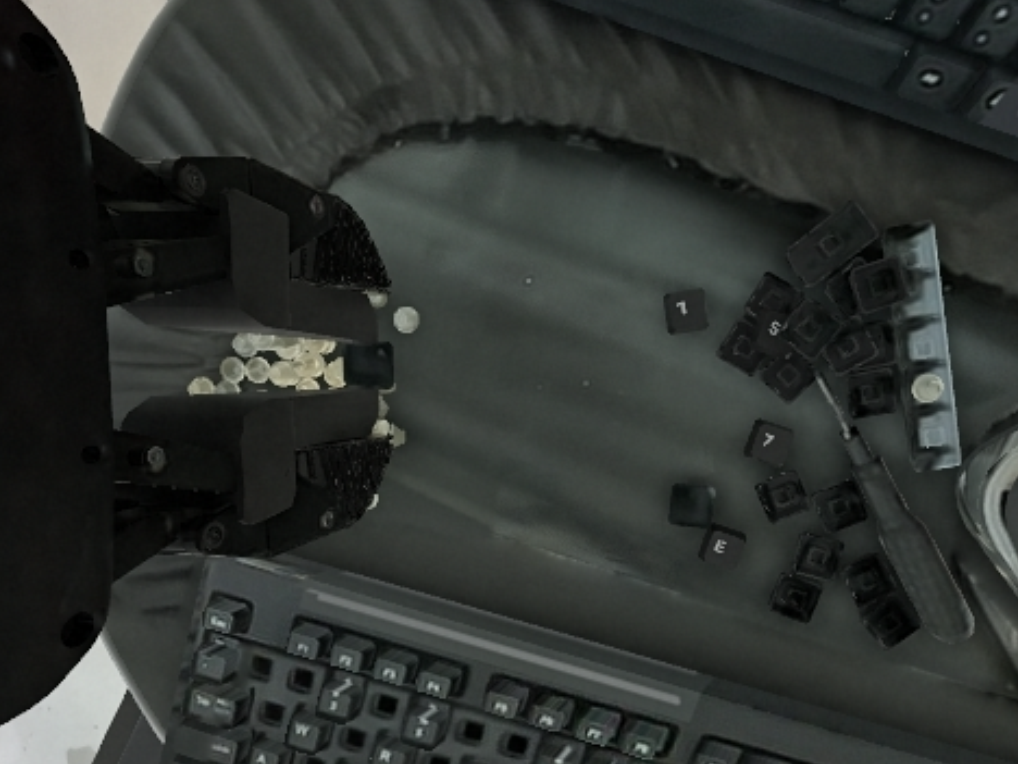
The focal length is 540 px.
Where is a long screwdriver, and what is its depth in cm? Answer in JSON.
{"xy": [908, 543], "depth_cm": 20.1}
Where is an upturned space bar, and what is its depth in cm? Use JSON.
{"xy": [912, 323], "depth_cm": 20.7}
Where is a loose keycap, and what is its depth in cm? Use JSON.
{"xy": [816, 334], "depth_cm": 19.4}
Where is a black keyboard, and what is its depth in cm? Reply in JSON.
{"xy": [447, 723], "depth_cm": 22.7}
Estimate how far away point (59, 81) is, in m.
0.06
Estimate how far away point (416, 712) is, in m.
0.22
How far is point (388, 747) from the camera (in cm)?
22.6
